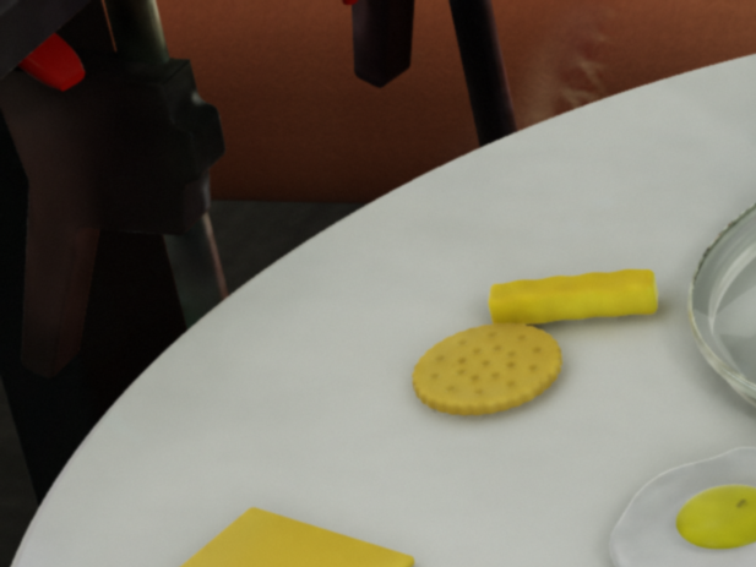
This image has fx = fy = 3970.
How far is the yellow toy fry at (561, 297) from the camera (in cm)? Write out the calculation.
True size: about 5.4 cm
Edge pixels: (488, 304), (657, 290)
Size in pixels = sqrt((657 - 488)^2 + (304 - 290)^2) = 170 px
Distance from the camera = focal length * true size / size in pixels = 3970 * 5.4 / 170 = 126.1 cm
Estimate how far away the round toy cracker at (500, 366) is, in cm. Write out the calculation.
True size: about 4.8 cm
Edge pixels: (413, 388), (561, 351)
Size in pixels = sqrt((561 - 413)^2 + (388 - 351)^2) = 153 px
Distance from the camera = focal length * true size / size in pixels = 3970 * 4.8 / 153 = 124.5 cm
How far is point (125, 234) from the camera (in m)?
1.60
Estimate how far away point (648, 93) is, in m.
1.39
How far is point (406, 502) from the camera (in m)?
1.19
